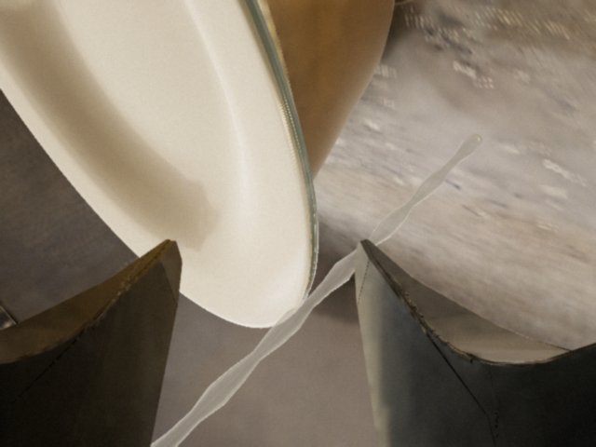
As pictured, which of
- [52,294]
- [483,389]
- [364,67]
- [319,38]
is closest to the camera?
[483,389]

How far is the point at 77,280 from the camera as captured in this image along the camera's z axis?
0.332 meters

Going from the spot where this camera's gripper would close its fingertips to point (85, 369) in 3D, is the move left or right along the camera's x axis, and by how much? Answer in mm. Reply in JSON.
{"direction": "left", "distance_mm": 26}

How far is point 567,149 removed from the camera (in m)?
0.181

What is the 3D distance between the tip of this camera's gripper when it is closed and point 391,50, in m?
0.103

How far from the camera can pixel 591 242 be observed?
0.196 metres

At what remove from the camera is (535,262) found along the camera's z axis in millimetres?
221

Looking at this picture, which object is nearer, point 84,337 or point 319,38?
point 84,337

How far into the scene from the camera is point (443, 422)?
79 millimetres

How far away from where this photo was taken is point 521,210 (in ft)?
0.689

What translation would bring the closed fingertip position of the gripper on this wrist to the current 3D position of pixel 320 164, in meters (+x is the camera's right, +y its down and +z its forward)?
(0.016, -0.022, 0.022)

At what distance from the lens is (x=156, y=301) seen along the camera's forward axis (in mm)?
128

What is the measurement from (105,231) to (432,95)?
23.0 cm

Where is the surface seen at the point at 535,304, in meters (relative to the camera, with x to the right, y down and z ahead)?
(0.103, 0.035, 0.233)

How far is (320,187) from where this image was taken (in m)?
0.297

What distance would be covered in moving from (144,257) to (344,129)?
0.488 ft

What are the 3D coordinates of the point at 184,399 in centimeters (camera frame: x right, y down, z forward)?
(-5.8, 9.1, 27.5)

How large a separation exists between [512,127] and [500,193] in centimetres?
3.1

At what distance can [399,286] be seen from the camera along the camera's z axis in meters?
0.107

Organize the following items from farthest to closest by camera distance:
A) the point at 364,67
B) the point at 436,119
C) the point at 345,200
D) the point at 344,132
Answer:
1. the point at 345,200
2. the point at 344,132
3. the point at 436,119
4. the point at 364,67

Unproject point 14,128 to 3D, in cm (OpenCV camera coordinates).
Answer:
(-16.4, -5.5, 31.0)

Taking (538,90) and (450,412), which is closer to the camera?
(450,412)

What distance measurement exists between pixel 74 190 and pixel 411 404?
29.4cm

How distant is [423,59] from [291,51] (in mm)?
92

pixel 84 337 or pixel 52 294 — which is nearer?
pixel 84 337

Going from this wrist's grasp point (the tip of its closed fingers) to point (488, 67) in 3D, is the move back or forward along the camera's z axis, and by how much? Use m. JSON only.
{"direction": "forward", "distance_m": 0.036}
